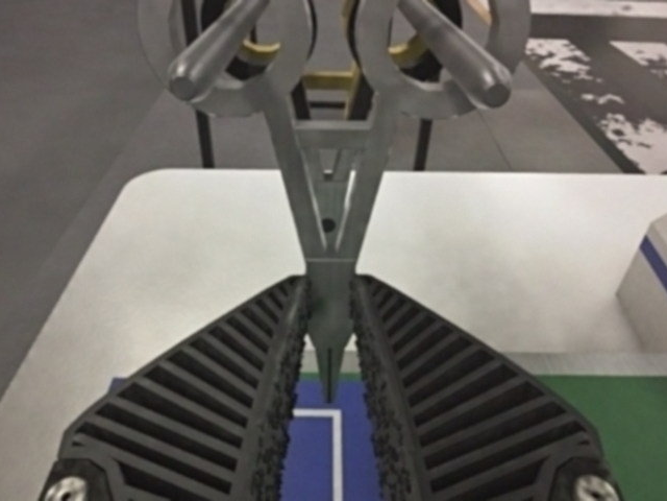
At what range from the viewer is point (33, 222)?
1786 mm

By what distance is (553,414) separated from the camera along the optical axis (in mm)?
74

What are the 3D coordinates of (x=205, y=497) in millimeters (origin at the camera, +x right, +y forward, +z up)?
(-15, 61, -29)

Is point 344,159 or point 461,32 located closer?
point 461,32

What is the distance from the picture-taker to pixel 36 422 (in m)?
0.298

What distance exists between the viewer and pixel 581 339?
36.0cm

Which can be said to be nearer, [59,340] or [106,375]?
[106,375]

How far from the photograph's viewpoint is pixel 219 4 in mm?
115

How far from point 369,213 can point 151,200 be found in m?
0.429

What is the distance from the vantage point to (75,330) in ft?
1.163

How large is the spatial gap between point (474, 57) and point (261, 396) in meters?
0.053

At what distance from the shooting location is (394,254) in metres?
0.430

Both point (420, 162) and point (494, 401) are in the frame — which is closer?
point (494, 401)

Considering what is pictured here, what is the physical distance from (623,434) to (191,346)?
0.700 feet

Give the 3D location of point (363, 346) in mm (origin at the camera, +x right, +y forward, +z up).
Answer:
(6, 95, -18)

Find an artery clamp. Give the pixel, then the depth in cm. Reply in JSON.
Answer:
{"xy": [329, 351], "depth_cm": 11.4}

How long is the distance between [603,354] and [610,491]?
222mm

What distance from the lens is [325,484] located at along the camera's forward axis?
19.7 cm
